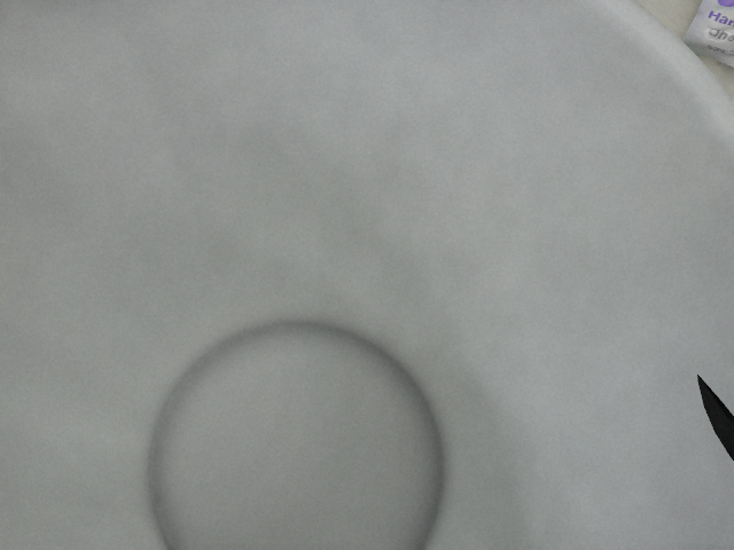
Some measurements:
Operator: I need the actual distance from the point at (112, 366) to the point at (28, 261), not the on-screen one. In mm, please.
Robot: Close to 38 millimeters.
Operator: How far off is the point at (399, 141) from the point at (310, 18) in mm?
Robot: Approximately 23 millimeters.
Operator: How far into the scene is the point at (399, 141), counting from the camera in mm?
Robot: It's roughly 105 millimeters from the lens.
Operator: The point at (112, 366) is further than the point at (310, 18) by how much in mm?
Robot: Just about 45 millimeters.
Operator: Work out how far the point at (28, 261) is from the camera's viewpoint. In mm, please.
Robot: Its depth is about 97 millimeters.
